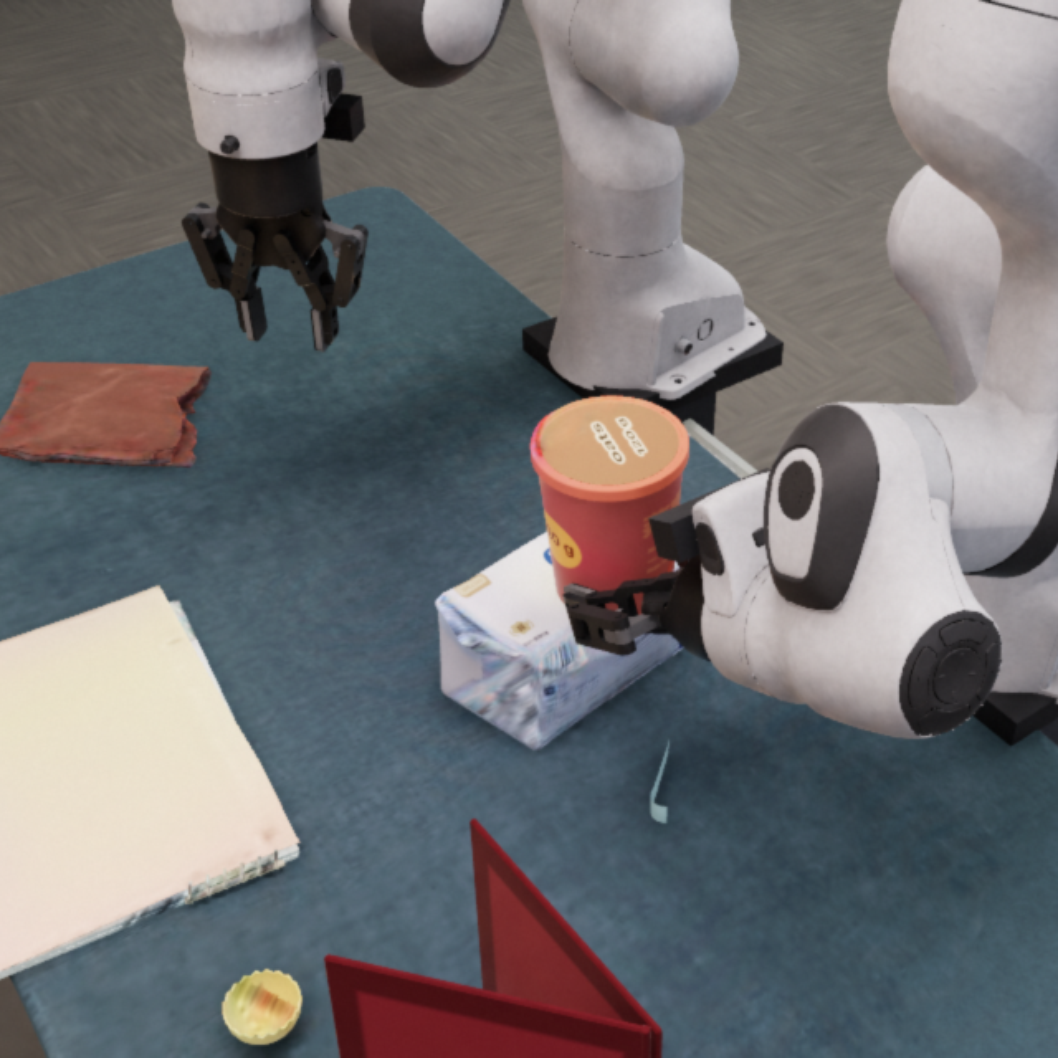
Prompt: Let's figure out how wide the small yellow cup is. Report lengths in cm. Answer in a sentence.
Response: To fit around the small yellow cup, the fingers should spread 4.8 centimeters.

Prompt: Distance from camera: which is greater, the small yellow cup or the orange-brown folded cloth? Answer in a sentence.
Response: Comparing how far the small yellow cup and the orange-brown folded cloth are from the camera, the farther is the orange-brown folded cloth.

